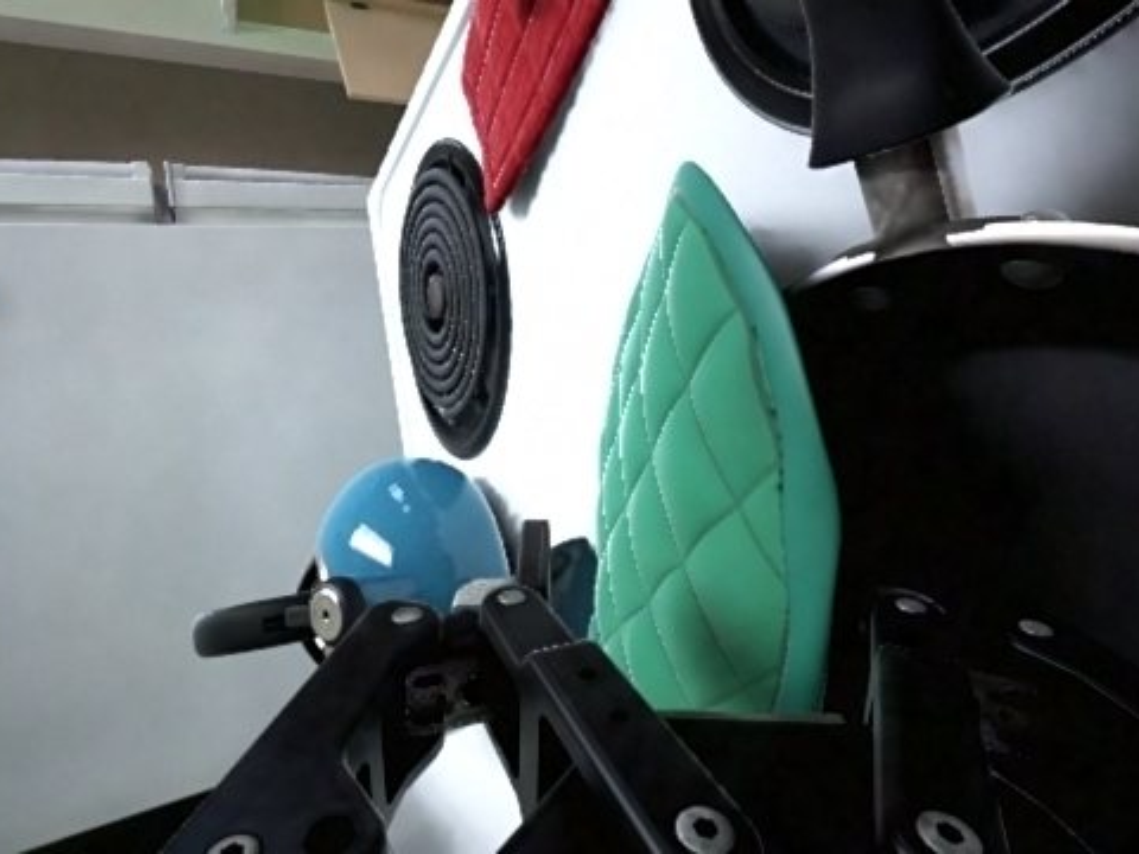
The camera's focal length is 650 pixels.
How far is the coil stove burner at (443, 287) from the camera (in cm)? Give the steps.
Physical size ≈ 18.7 cm
Endpoints: (443, 170), (443, 419)
Size in the image = 419 - 170 = 249 px
Distance from the camera = focal length * physical size / size in the image = 650 * 18.7 / 249 = 48.8 cm
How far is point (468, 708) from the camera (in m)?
0.11
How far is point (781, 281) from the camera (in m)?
0.22
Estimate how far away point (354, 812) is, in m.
0.07
